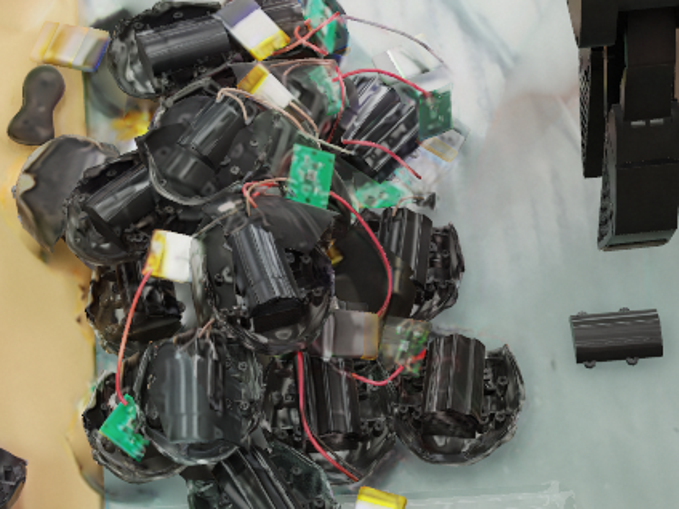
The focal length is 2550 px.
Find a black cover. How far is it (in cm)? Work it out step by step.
Position in the image: (623, 336)
Edge pixels: (573, 341), (661, 334)
Span in pixels = sqrt((661 - 573)^2 + (341 - 334)^2) = 88 px
True span ≈ 3.8 cm
Distance from the camera = focal length * true span / span in pixels = 2550 * 3.8 / 88 = 110.1 cm
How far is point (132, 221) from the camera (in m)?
1.071
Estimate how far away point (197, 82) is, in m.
1.083
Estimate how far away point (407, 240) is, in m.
1.092
